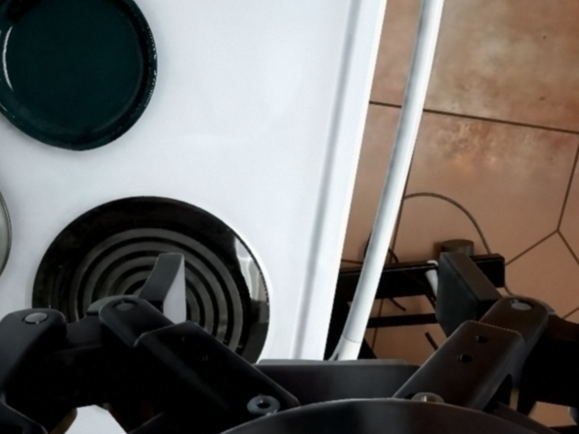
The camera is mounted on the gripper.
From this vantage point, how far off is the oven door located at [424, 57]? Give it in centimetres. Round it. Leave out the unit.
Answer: 56
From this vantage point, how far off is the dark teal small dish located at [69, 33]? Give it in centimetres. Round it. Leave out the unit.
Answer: 47
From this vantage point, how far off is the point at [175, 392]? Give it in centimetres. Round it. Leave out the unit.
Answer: 13
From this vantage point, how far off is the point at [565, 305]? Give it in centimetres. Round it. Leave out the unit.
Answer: 150
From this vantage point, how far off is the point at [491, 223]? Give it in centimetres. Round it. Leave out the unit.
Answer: 146
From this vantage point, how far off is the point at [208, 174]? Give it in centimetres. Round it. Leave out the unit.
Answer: 51
